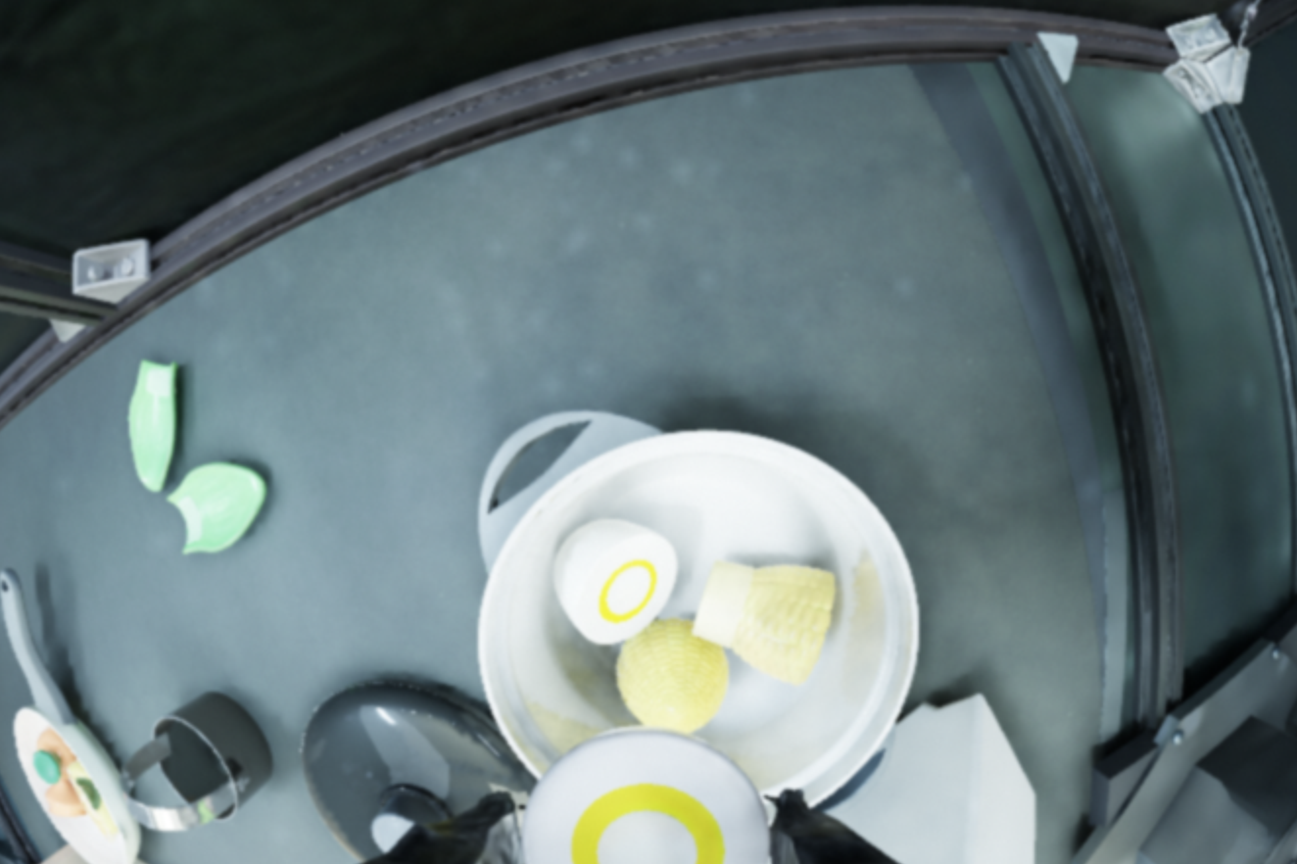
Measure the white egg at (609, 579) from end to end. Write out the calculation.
Physical size ~ 3.6 cm
Opposite edges: (570, 619), (656, 533)
Apparent size = sqrt((656 - 570)**2 + (619 - 533)**2) = 122 px
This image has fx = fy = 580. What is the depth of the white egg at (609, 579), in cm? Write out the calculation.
Depth = focal length * physical size / apparent size = 580 * 3.6 / 122 = 17.1 cm
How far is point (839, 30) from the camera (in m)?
0.183
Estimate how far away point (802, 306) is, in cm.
19.8
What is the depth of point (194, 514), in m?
0.187
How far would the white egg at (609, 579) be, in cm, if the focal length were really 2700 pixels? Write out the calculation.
Depth = focal length * physical size / apparent size = 2700 * 3.6 / 122 = 79.7 cm
